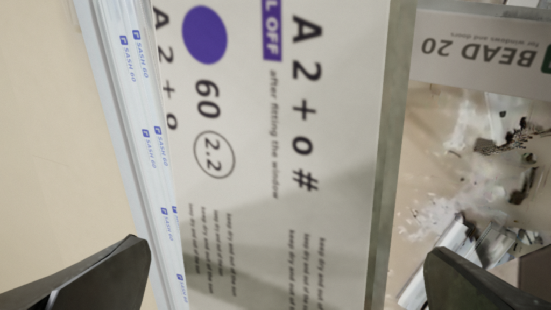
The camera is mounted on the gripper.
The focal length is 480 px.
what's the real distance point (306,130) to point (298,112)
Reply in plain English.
distance from point (306,130) to point (298,112) is roughly 4mm
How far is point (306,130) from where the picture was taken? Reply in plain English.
The z-distance from the camera to point (306,130) is 104mm.
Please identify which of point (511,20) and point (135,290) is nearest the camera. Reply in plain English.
Between point (511,20) and point (135,290), the one closer to the camera is point (135,290).
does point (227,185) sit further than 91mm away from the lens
yes
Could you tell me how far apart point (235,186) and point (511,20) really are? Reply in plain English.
Measured in 3D, the distance from point (235,186) to point (511,20) is 198mm.
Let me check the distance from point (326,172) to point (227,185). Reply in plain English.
Point (227,185) lies at a distance from point (326,172) of about 28mm.
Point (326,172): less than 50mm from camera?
no
